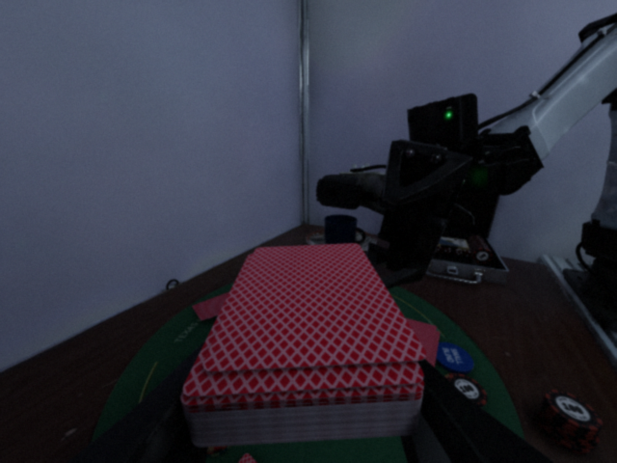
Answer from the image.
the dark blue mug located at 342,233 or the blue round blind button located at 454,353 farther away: The dark blue mug.
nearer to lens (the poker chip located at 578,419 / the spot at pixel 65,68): The poker chip located at 578,419.
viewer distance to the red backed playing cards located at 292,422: 62 mm.
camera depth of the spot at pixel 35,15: 324 mm.
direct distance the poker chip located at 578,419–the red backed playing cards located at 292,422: 338 mm.
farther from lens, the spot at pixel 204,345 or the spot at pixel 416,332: The spot at pixel 416,332.
